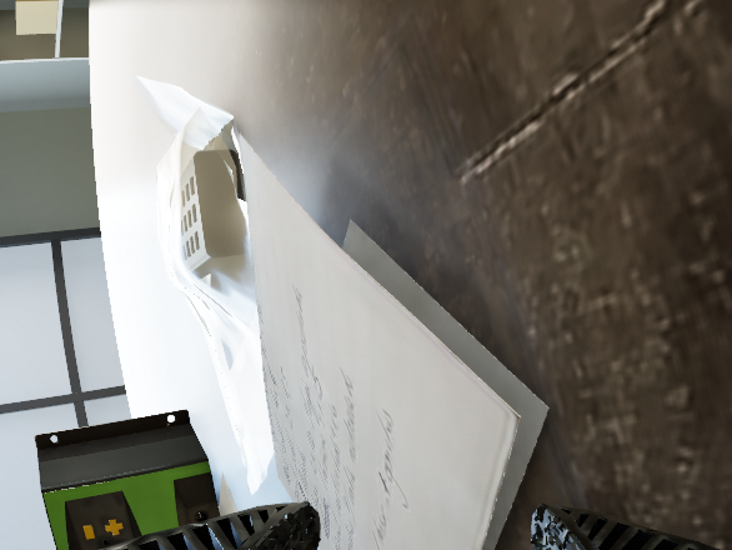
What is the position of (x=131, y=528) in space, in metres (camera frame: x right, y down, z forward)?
(-0.143, 0.151, 0.343)

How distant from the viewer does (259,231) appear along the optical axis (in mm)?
165

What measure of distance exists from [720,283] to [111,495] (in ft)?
1.164

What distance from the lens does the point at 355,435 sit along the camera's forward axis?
0.149 m

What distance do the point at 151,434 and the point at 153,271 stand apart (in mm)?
130

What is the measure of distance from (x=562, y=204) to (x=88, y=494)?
0.336m

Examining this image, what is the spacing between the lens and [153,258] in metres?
0.457

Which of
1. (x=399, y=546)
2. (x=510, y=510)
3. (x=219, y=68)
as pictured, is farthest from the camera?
(x=219, y=68)

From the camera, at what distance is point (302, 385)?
17.4 centimetres

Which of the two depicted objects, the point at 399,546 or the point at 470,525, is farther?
the point at 399,546

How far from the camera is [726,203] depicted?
0.237ft

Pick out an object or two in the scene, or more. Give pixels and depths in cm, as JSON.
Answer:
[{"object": "handwritten note", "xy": [400, 425], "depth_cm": 12.2}]

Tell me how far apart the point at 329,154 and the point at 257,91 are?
2.50 inches

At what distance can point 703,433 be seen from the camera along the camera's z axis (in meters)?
0.079

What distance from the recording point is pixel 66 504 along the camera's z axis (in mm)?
326

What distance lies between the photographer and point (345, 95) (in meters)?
0.160

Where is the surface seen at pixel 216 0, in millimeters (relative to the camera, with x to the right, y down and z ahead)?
(-69, -121, 259)

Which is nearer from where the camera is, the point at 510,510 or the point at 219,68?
the point at 510,510
